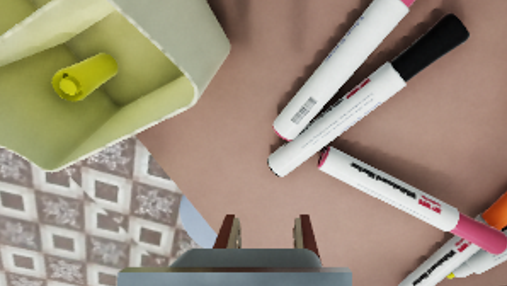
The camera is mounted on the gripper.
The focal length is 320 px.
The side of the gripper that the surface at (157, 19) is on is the left.
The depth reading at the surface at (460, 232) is twenty centimetres.
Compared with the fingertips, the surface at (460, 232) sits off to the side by twelve centimetres to the right.
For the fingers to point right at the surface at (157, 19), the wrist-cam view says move up.
